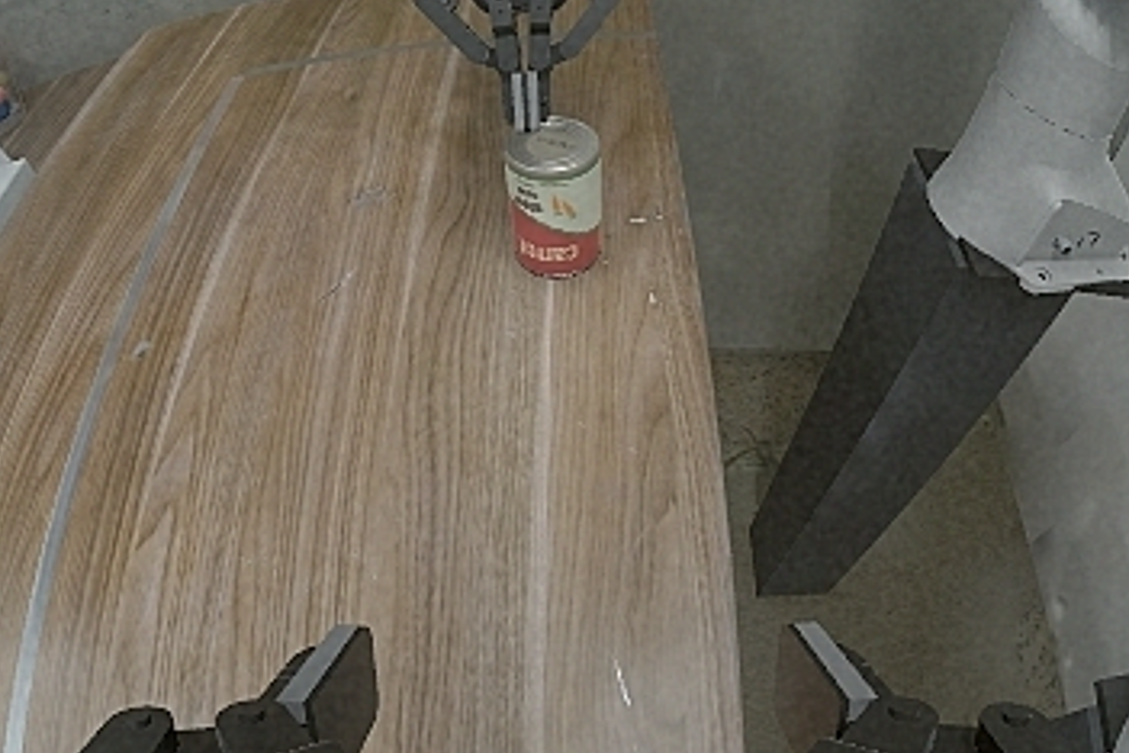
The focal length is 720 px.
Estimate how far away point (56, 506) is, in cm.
44.8
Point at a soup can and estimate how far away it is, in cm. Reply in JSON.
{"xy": [561, 149], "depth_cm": 44.0}
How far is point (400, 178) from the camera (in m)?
0.583
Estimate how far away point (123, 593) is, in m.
0.416
